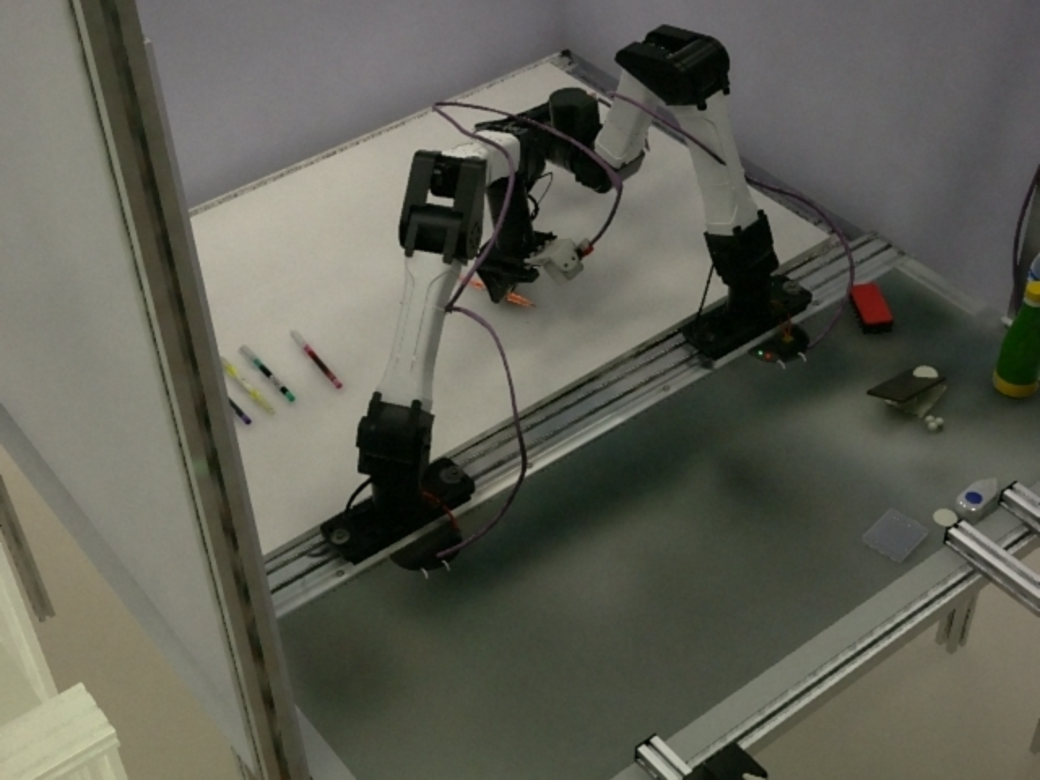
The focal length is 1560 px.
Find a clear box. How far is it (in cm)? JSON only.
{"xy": [886, 533], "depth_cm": 194.4}
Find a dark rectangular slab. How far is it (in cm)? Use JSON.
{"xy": [912, 384], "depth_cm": 210.8}
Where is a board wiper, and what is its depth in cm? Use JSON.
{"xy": [868, 301], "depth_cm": 226.3}
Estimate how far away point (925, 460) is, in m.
2.053
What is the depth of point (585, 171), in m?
2.273
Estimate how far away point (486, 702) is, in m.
1.791
